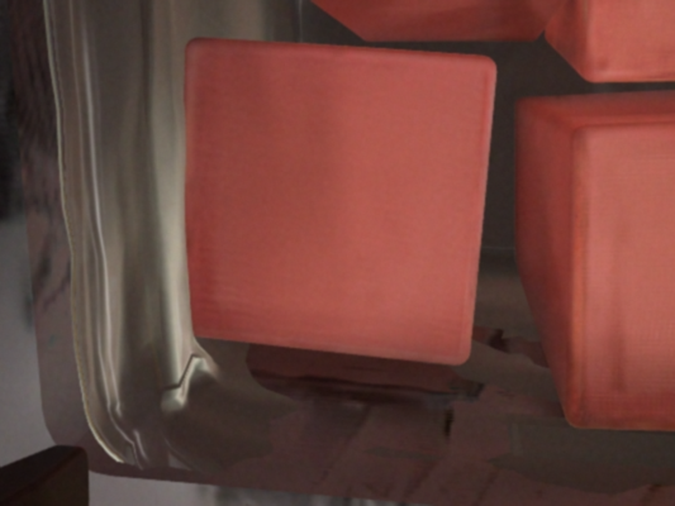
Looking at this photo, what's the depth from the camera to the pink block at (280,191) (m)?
0.216 meters
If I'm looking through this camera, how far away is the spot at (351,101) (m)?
0.209 meters
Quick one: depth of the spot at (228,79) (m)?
0.213 meters
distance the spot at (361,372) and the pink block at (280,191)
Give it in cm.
7.5 centimeters
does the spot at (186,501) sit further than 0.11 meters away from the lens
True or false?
True
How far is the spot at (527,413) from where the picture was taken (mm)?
227 millimeters
